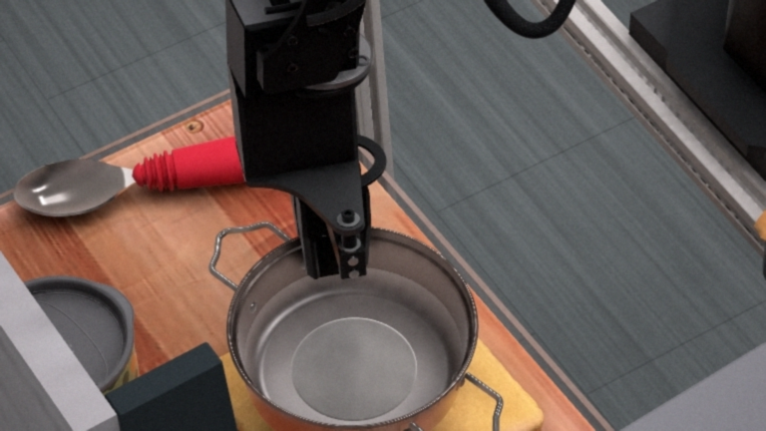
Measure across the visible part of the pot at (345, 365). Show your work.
Real size ~ 10.4 cm
Edge pixels: (226, 326), (478, 326)
Size in the image = 478 - 226 = 252 px
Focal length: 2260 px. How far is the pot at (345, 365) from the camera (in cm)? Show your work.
Depth = focal length * real size / size in the image = 2260 * 10.4 / 252 = 93.3 cm
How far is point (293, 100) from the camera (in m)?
0.883
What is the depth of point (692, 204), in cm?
204.0
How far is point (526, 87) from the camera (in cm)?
213.8
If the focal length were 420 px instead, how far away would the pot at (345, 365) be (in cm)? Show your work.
Depth = focal length * real size / size in the image = 420 * 10.4 / 252 = 17.3 cm
